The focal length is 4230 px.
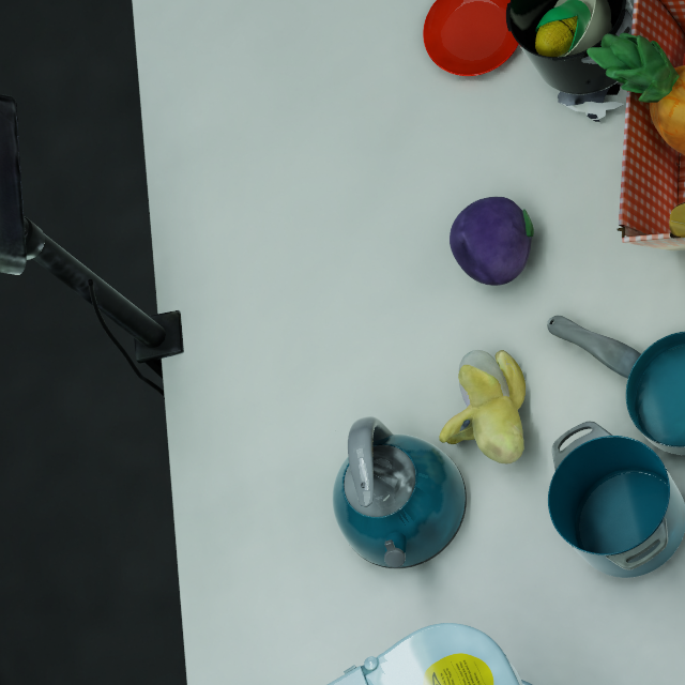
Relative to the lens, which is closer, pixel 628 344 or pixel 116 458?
pixel 628 344

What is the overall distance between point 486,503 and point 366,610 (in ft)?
0.49

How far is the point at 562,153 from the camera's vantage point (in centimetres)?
399.7

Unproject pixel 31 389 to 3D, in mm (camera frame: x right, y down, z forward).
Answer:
(-365, 55, 4968)

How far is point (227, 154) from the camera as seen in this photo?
4.11 metres

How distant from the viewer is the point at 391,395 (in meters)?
3.97

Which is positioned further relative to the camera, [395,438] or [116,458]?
[116,458]

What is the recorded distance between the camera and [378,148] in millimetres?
4060

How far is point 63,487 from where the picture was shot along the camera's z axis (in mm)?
4910

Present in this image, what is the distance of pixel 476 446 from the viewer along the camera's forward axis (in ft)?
12.86

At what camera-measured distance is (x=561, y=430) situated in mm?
3899

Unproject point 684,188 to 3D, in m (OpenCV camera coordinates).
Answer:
(0.319, -0.143, 3.937)

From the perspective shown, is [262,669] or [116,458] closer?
[262,669]

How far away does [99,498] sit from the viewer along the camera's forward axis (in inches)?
192.56

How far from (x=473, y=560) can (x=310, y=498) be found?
0.575 feet

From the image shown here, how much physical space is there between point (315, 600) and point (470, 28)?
582 mm

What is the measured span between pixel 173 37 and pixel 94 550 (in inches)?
34.98
